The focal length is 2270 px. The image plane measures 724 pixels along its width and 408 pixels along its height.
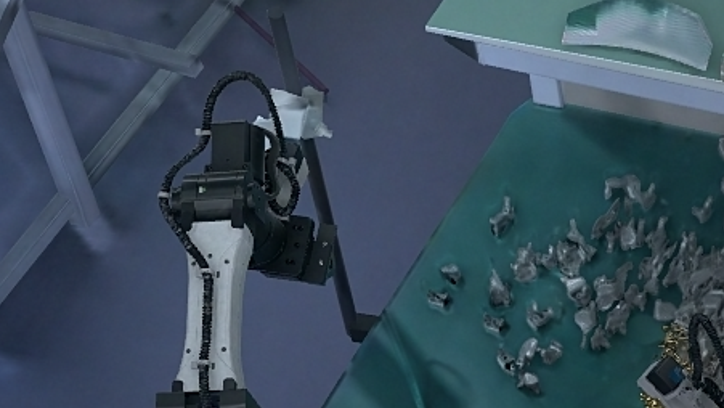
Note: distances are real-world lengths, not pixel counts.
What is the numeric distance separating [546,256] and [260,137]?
63.0 centimetres

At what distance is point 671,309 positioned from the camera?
110.10 inches

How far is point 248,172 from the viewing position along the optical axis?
7.530ft

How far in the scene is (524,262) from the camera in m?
2.90

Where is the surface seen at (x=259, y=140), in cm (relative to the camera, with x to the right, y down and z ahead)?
(-10.8, -6.7, 238.3)

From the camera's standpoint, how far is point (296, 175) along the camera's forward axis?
2.44 metres

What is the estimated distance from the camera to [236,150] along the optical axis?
2351 millimetres

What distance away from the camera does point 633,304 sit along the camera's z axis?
9.248ft

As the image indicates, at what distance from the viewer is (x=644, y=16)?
8.878ft

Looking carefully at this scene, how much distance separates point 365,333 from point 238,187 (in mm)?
830

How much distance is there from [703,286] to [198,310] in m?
0.82

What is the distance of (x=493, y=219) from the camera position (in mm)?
2958

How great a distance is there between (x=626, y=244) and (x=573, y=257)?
0.223 feet

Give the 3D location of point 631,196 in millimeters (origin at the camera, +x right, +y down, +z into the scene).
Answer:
(347, -9, 2949)

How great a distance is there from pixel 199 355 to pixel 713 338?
545mm

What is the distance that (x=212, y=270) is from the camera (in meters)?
2.23

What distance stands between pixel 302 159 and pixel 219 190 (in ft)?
0.75

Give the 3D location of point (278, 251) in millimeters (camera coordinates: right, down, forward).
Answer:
(-89, 51, 2426)
